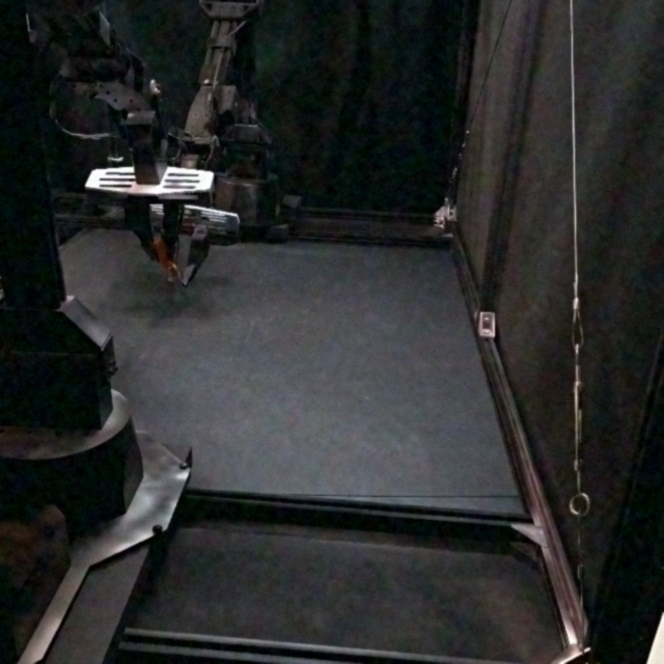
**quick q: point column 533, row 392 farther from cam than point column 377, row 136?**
No

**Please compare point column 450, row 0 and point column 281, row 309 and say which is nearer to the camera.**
Point column 281, row 309

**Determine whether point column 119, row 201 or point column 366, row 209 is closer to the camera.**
Point column 119, row 201

